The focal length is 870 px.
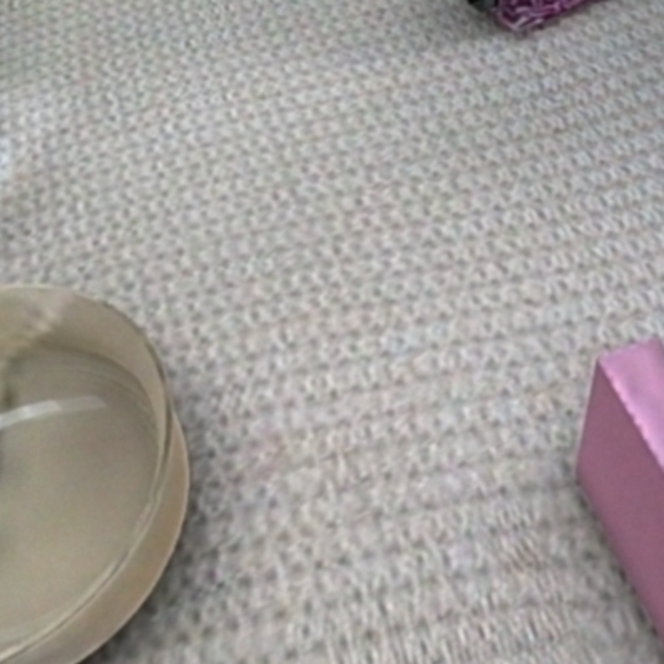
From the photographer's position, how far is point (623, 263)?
309 millimetres

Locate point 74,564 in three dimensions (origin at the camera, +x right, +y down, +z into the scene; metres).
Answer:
(-0.079, 0.071, 0.266)

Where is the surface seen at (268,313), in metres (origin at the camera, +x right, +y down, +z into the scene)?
(-0.023, -0.007, 0.318)

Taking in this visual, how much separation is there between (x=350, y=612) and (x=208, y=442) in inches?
2.92

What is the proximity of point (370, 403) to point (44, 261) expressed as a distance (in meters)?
0.152

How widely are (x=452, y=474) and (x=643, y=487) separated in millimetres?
72

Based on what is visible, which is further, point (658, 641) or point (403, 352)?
point (403, 352)

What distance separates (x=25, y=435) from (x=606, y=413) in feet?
0.614

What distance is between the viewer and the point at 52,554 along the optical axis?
0.883 feet

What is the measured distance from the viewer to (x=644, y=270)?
12.07 inches

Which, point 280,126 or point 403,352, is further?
point 280,126

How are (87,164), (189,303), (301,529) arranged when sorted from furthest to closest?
(87,164) → (189,303) → (301,529)

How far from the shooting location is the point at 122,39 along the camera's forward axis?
0.427 meters

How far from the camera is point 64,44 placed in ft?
1.418

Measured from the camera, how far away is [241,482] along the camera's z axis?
282 mm

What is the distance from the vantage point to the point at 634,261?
30.9 centimetres

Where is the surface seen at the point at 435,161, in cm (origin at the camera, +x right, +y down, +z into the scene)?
(4.2, -6.9, 35.0)

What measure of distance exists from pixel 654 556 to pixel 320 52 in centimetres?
27.1

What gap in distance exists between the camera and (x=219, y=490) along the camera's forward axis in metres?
0.281

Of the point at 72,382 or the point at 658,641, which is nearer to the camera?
the point at 658,641

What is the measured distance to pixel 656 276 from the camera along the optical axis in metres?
0.304

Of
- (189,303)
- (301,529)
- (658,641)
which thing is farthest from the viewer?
(189,303)

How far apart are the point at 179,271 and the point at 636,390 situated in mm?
187
